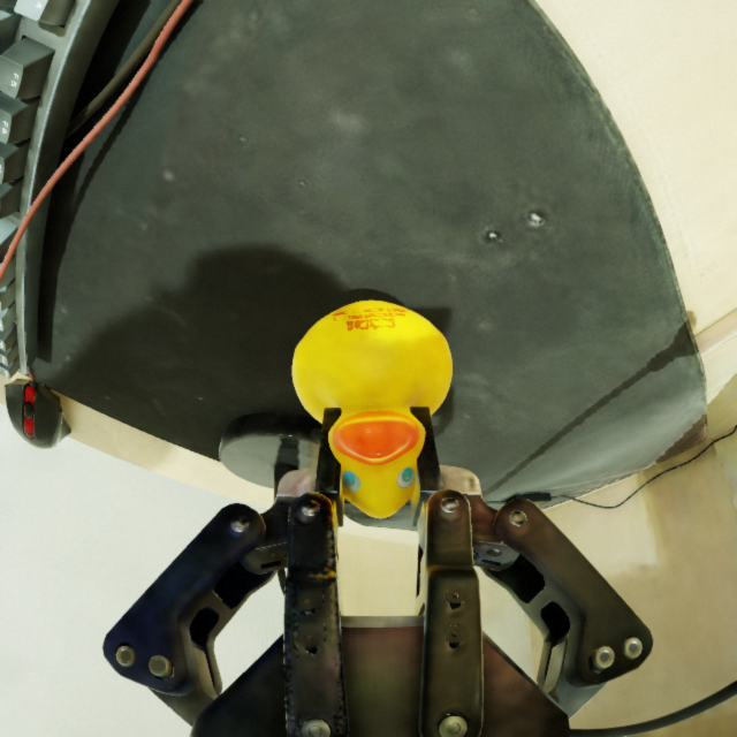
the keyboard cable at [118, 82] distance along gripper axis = 4.0 cm
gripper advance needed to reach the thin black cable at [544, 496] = 12.0 cm
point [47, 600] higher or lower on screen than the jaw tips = Lower
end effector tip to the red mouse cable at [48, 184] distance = 16.8 cm
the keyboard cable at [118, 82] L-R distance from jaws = Left: 9.7 cm
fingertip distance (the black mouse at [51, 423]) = 32.7 cm
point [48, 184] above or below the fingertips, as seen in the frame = Above
